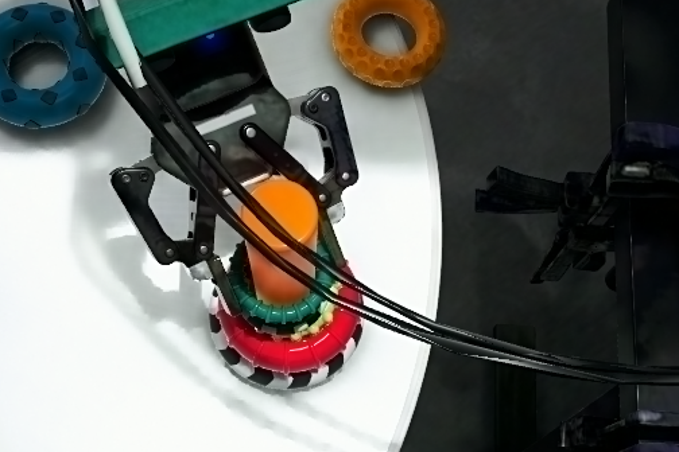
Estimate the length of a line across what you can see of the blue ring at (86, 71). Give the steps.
Real size: about 9.4 cm
Edge pixels: (4, 11), (60, 123)
Apparent size = sqrt((60 - 4)^2 + (123 - 11)^2) = 125 px
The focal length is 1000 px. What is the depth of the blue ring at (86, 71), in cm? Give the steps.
Distance = focal length * real size / apparent size = 1000 * 9.4 / 125 = 75.2 cm
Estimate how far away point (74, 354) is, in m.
0.680
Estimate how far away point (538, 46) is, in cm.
203.2
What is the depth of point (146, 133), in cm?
73.3
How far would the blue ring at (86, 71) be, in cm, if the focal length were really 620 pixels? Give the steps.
Distance = focal length * real size / apparent size = 620 * 9.4 / 125 = 46.6 cm
